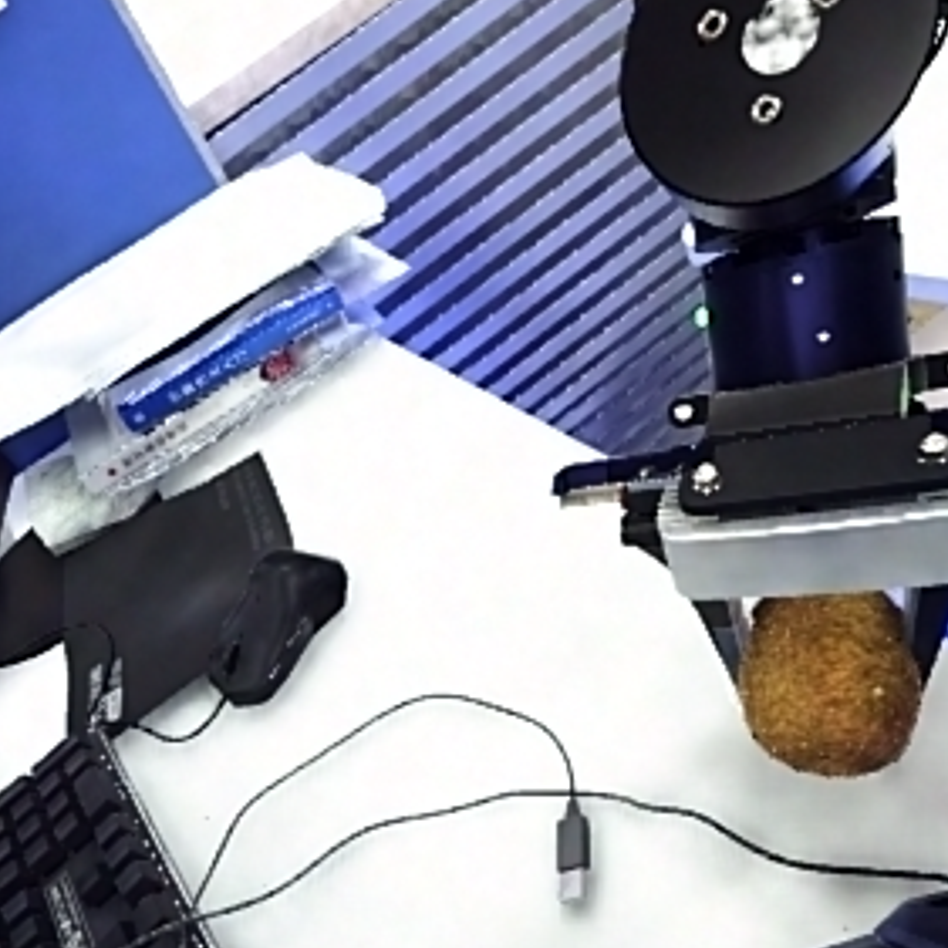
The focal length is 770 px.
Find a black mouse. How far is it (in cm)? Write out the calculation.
Location: (315, 585)
Edge pixels: (216, 691), (325, 553)
Size in the image = √((325 - 216)² + (691 - 553)²) = 176 px
Actual size ≈ 11.1 cm
Distance = focal length · actual size / size in the image = 770 · 11.1 / 176 = 48.6 cm
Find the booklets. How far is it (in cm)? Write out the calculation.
Location: (177, 453)
Edge pixels: (120, 492), (364, 327)
Size in the image = √((364 - 120)² + (492 - 327)²) = 295 px
Actual size ≈ 28.0 cm
Distance = focal length · actual size / size in the image = 770 · 28.0 / 295 = 73.1 cm
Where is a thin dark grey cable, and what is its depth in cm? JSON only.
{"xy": [575, 875], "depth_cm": 31.7}
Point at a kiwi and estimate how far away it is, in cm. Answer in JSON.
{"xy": [865, 703], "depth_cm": 23.8}
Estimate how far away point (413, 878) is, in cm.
35.9
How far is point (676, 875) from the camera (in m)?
0.310
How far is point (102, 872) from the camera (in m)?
0.391
